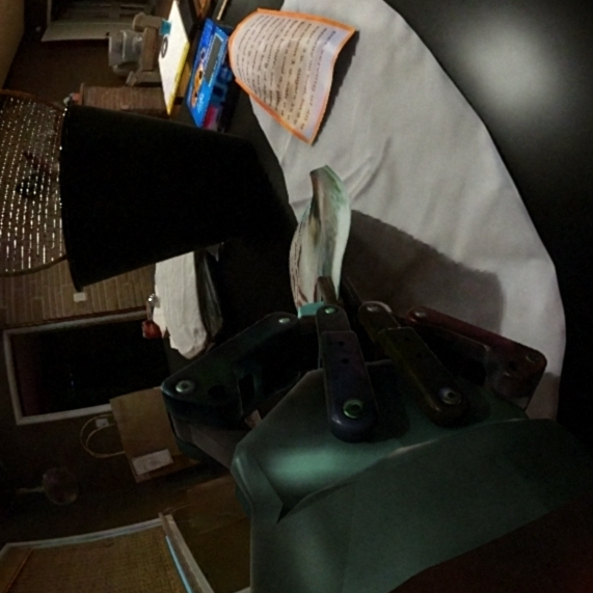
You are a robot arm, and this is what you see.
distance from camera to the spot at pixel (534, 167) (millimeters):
167
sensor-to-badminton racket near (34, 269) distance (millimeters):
280
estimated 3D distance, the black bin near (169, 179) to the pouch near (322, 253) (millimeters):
271
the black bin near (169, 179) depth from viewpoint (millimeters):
362
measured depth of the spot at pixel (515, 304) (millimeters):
182
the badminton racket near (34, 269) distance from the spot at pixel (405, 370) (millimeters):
368
